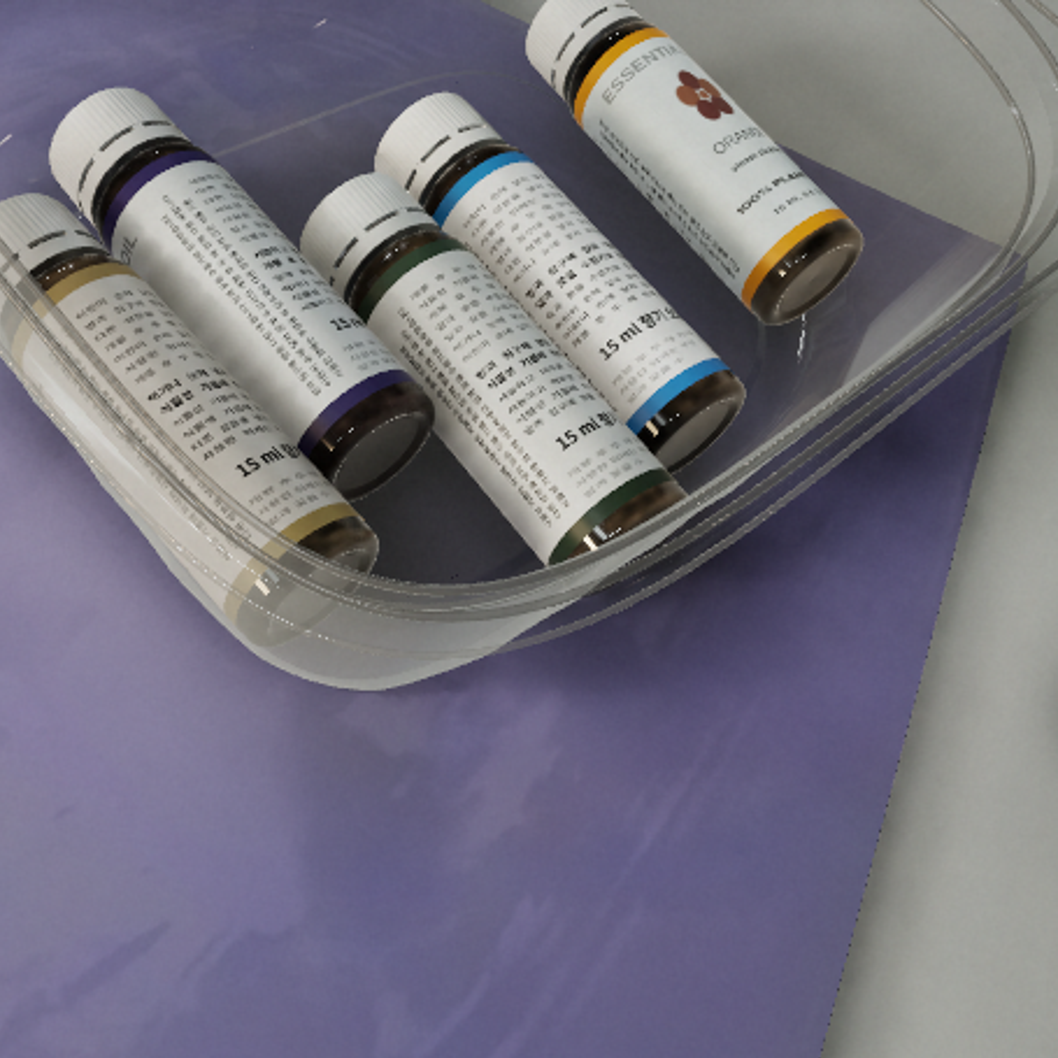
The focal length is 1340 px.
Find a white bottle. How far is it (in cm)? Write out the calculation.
Position in the image: (738, 168)
Endpoints: (588, 50), (829, 294)
Apparent span = sqrt((829 - 588)**2 + (294 - 50)**2) = 343 px
True span ~ 6.6 cm
Distance from the camera = focal length * true span / apparent span = 1340 * 6.6 / 343 = 25.8 cm
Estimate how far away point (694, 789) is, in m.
0.203
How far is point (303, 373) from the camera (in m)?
0.199
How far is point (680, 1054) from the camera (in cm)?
18.1
